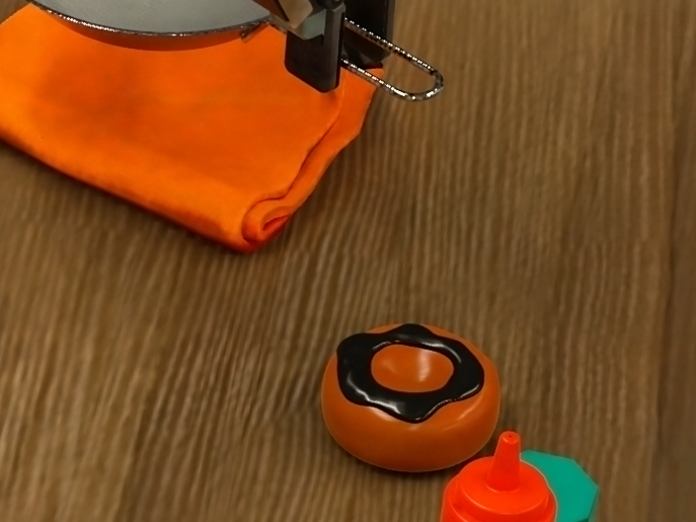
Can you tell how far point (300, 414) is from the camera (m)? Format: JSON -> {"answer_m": 1.48}
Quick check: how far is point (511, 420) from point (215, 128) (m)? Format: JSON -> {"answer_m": 0.18}
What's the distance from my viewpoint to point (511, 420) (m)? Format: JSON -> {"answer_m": 1.48}
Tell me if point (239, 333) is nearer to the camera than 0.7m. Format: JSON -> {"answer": false}
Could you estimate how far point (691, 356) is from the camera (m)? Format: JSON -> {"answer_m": 1.51}
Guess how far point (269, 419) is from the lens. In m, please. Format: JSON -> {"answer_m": 1.48}
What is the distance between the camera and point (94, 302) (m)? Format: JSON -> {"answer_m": 1.52}
